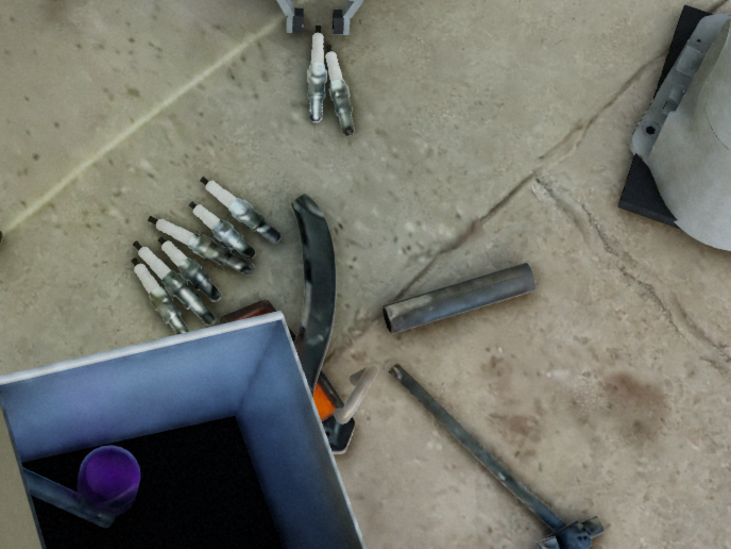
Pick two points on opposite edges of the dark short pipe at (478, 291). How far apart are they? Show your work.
Physical size ≈ 13.1 cm
Edge pixels: (384, 320), (533, 275)
Apparent size = √((533 − 384)² + (320 − 275)²) = 156 px
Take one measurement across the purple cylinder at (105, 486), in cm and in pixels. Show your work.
Physical size ≈ 6.7 cm
Edge pixels: (48, 502), (141, 477)
Apparent size = √((141 − 48)² + (502 − 477)²) = 96 px
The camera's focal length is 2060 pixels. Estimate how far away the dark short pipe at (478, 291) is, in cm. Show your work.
Depth = focal length × physical size ÷ apparent size = 2060 × 13.1 ÷ 156 = 173.0 cm
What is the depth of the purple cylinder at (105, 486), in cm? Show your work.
Depth = focal length × physical size ÷ apparent size = 2060 × 6.7 ÷ 96 = 143.8 cm
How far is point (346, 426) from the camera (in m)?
1.666
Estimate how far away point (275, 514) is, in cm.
150.4
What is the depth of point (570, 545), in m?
1.628
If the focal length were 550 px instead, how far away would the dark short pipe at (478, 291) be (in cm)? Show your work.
Depth = focal length × physical size ÷ apparent size = 550 × 13.1 ÷ 156 = 46.2 cm
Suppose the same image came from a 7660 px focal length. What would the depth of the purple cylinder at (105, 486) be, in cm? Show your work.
Depth = focal length × physical size ÷ apparent size = 7660 × 6.7 ÷ 96 = 534.6 cm
